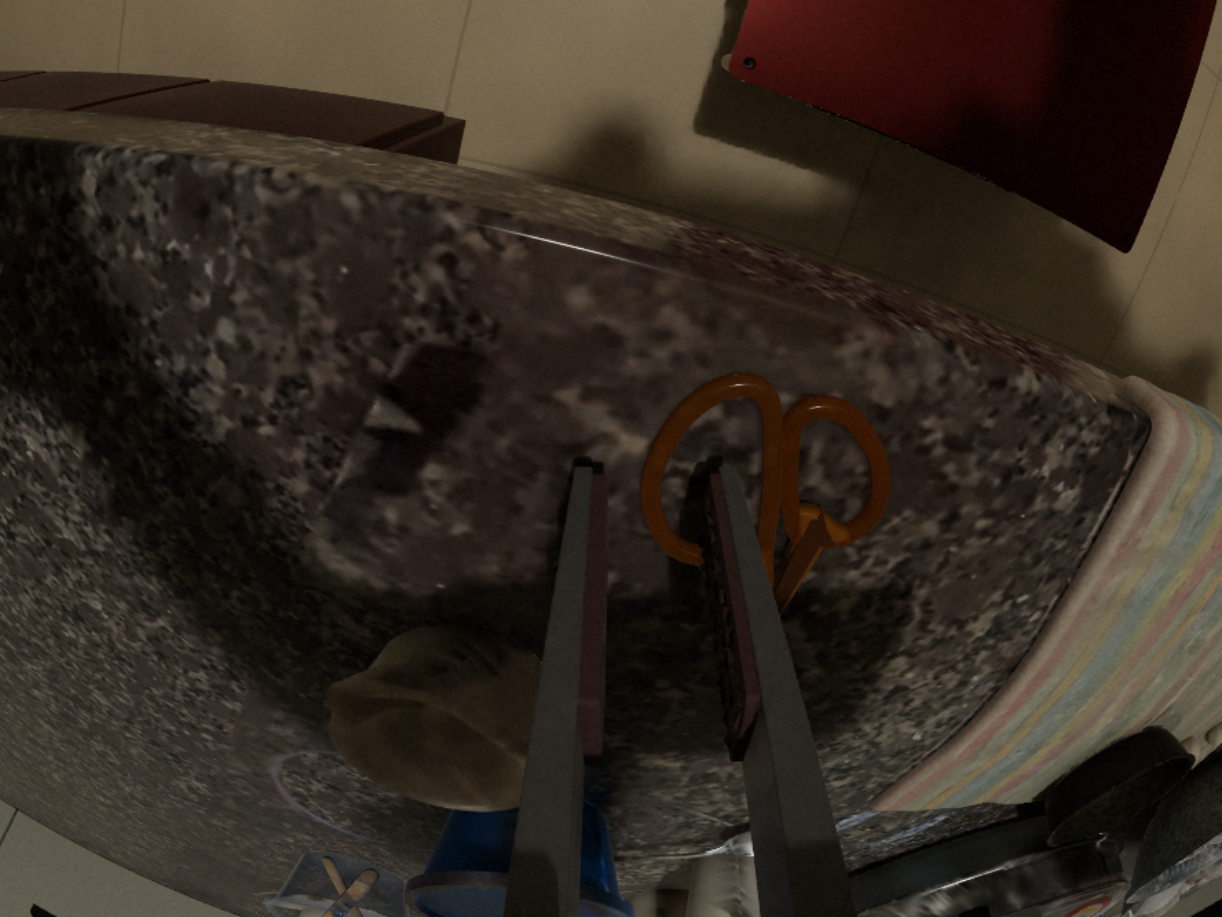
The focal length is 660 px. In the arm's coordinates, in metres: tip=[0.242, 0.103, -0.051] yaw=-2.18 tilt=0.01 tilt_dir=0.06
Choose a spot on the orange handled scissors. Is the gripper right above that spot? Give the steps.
Orange handled scissors: at (823, 529)
Spot straight below the gripper: (653, 488)
Gap right in the picture ≈ 0.040 m
Gap up in the picture ≈ -0.012 m
Picture right, in the arm's axes = (cos(yaw), sin(yaw)) = (cos(-2.18), sin(-2.18)) = (-0.572, -0.820)
Picture up, in the arm's axes = (-sin(yaw), cos(yaw)) = (0.820, -0.572)
Move = gap right × picture right + gap up × picture up = 0.040 × (-0.572, -0.820) + (-0.012) × (0.820, -0.572) = (-0.033, -0.026) m
New position = tip + move = (0.242, 0.103) + (-0.033, -0.026) = (0.209, 0.077) m
Distance to move = √((-0.033)² + (-0.026)²) = 0.042 m
Lined up (within 0.02 m)? 0.042 ≥ 0.02, so no
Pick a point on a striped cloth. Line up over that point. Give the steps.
Striped cloth: at (1191, 488)
Spot straight below the gripper: (653, 488)
Gap right in the picture ≈ 0.162 m
Gap up in the picture ≈ -0.007 m
Picture right, in the arm's axes = (cos(yaw), sin(yaw)) = (cos(-2.18), sin(-2.18)) = (-0.572, -0.820)
Picture up, in the arm's axes = (-sin(yaw), cos(yaw)) = (0.820, -0.572)
Move = gap right × picture right + gap up × picture up = 0.162 × (-0.572, -0.820) + (-0.007) × (0.820, -0.572) = (-0.098, -0.129) m
New position = tip + move = (0.242, 0.103) + (-0.098, -0.129) = (0.144, -0.026) m
Distance to move = √((-0.098)² + (-0.129)²) = 0.162 m
Lined up before moving (within 0.02 m)? 0.162 ≥ 0.02, so no
